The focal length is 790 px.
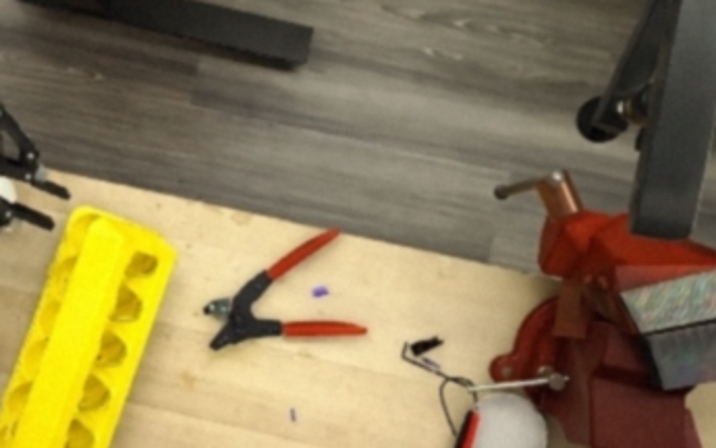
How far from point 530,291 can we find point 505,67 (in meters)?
1.049

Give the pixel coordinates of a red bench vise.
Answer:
(602, 341)

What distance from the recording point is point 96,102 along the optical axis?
1734mm

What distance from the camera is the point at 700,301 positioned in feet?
2.345

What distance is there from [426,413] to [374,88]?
1.065m

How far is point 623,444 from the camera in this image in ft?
2.410

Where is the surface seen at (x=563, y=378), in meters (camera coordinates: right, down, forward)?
(0.196, 0.151, 0.805)

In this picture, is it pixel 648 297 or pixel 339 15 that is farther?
pixel 339 15

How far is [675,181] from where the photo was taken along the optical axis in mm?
488

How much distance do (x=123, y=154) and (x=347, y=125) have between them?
1.677 ft

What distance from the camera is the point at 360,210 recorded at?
178.7cm

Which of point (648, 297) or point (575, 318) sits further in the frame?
point (575, 318)

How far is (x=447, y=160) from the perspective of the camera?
180.6cm

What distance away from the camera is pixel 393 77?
1796 mm

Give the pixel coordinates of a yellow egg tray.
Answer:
(84, 413)

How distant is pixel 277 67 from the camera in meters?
1.773

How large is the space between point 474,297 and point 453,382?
93mm

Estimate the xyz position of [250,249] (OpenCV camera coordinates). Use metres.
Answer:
(-0.116, 0.028, 0.840)

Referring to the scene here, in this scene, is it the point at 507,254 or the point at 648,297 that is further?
the point at 507,254
